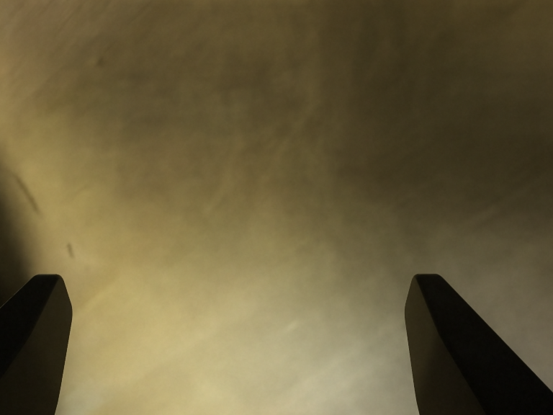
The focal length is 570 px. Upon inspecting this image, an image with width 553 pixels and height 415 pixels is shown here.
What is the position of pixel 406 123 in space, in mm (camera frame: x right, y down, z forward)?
(38, -25, 169)

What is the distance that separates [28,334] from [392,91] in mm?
126

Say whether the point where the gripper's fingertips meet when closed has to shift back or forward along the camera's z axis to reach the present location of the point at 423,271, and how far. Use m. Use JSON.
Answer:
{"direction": "forward", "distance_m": 0.074}

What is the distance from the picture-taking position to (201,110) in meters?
0.185

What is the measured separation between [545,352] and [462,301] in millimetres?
95

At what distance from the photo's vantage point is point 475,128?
0.540ft

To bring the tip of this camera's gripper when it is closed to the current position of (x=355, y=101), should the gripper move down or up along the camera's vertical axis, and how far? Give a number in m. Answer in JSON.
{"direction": "up", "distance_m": 0.047}

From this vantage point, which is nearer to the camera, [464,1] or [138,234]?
[464,1]

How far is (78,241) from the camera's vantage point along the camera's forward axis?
0.200m

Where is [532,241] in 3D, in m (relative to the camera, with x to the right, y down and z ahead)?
(0.072, 0.009, 0.163)

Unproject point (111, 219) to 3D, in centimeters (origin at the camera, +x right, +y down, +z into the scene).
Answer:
(-5.8, 0.4, 19.6)

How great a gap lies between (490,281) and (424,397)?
8.8cm

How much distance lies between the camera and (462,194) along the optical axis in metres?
0.167

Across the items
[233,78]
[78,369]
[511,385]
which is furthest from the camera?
[78,369]

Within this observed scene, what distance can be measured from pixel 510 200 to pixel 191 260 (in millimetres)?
100

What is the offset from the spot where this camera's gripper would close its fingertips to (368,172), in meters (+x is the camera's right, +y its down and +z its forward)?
(0.034, -0.025, 0.076)

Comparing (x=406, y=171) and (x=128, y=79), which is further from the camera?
(x=128, y=79)

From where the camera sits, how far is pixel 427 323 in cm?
8.6

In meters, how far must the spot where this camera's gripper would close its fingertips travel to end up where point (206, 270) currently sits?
0.094

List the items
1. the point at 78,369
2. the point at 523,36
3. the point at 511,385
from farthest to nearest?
the point at 78,369 > the point at 523,36 > the point at 511,385

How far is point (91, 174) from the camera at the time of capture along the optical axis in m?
0.197

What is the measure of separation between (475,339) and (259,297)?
0.111m

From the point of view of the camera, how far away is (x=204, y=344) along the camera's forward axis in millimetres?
190

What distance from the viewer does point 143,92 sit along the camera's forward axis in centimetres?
19.0

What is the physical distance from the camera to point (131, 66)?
0.625 ft

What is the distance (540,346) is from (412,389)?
3.8 cm

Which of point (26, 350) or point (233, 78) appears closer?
point (26, 350)
